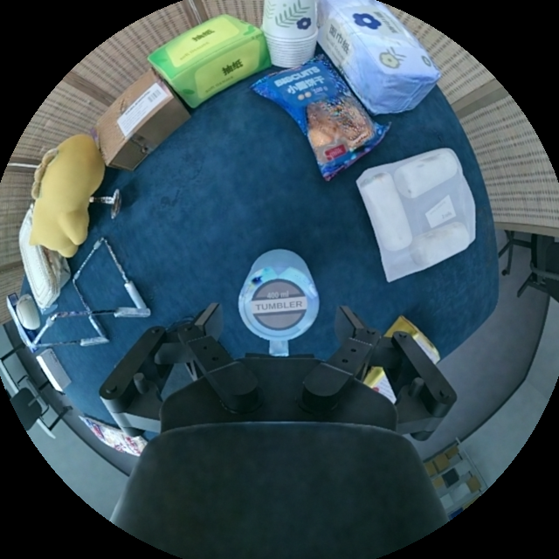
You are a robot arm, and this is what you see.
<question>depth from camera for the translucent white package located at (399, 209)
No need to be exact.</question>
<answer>0.19 meters</answer>
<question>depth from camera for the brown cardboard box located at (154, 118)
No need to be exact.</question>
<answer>0.16 meters</answer>
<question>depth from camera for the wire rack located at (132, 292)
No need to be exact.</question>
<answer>0.25 meters</answer>
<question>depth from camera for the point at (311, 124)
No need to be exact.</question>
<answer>0.18 meters</answer>
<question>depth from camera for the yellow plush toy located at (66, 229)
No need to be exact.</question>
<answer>0.17 meters</answer>
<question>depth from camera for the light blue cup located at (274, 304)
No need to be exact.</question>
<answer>0.16 meters</answer>
